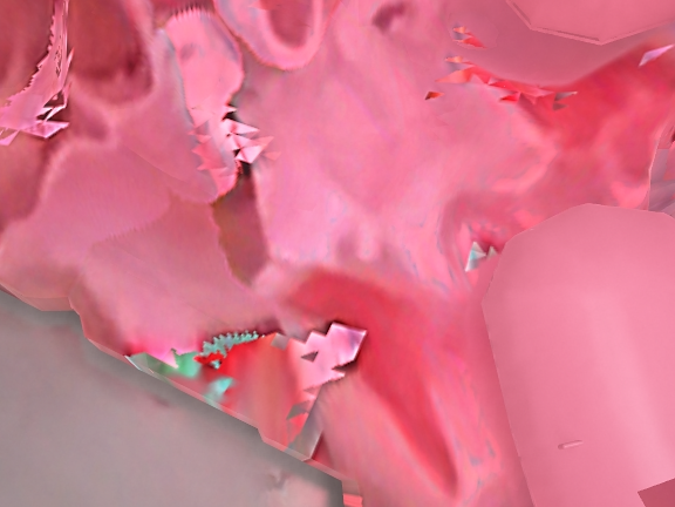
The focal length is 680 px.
closer to camera (the spot at (x=347, y=72) vs the spot at (x=520, y=262)):
the spot at (x=520, y=262)
closer to camera (the spot at (x=506, y=320) vs the spot at (x=36, y=435)):
the spot at (x=506, y=320)
closer to camera (the spot at (x=211, y=133) vs the spot at (x=625, y=261)):
the spot at (x=625, y=261)
depth at the spot at (x=163, y=352):
18cm
Euclidean the spot at (x=36, y=435)–the spot at (x=347, y=72):
13cm
the spot at (x=506, y=320) ↔ the spot at (x=625, y=261) distance:
3cm
the spot at (x=163, y=352) to the spot at (x=520, y=262) straight line:
9cm
